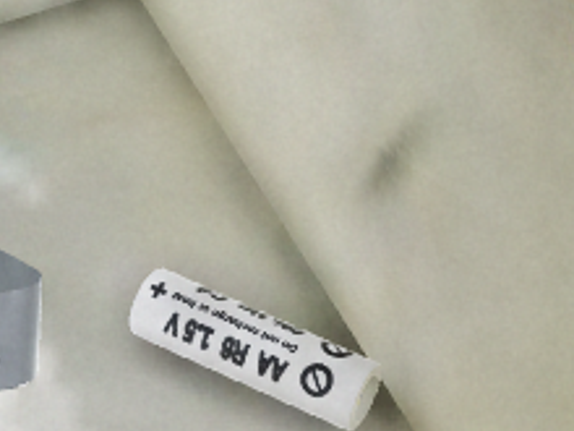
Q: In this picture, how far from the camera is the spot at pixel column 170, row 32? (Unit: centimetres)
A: 61.7
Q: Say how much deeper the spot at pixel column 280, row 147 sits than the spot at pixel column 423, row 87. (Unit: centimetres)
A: 7.6
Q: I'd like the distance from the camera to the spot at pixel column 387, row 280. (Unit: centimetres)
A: 54.2
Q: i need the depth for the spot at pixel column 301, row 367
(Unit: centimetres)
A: 54.3
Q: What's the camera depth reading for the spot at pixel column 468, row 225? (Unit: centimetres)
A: 50.1
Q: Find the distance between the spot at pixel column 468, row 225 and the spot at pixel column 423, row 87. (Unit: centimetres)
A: 2.5
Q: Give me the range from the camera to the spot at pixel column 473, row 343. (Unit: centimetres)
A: 51.3
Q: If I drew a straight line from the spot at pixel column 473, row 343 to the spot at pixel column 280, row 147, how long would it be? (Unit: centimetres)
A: 8.0
